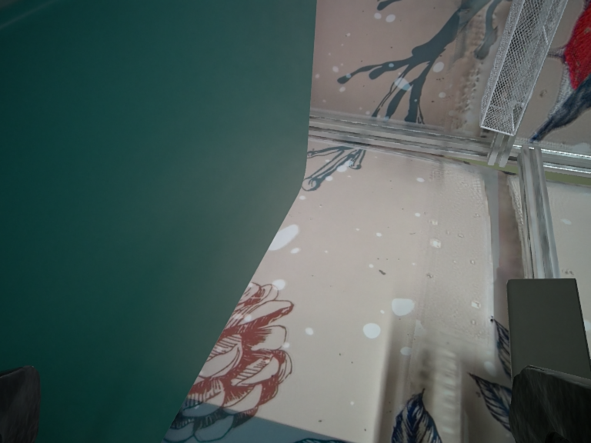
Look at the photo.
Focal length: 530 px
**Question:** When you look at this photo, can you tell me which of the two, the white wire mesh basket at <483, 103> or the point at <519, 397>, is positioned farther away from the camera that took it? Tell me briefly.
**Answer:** The white wire mesh basket at <483, 103> is the more distant one.

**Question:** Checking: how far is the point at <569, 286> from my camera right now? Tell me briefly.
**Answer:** The depth is 0.526 meters.

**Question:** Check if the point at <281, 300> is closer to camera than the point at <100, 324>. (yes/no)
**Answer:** no

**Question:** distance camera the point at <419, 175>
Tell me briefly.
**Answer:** It's roughly 0.919 meters from the lens.

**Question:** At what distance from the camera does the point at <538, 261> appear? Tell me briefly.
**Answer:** 0.695 meters.

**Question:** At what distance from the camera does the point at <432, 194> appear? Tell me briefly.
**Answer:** I'd estimate 0.884 meters.

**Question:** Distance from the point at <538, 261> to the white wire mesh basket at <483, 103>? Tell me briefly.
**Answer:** Best guess: 0.264 meters.

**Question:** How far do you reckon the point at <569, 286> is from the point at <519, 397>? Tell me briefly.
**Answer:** Around 0.486 meters, point to point.

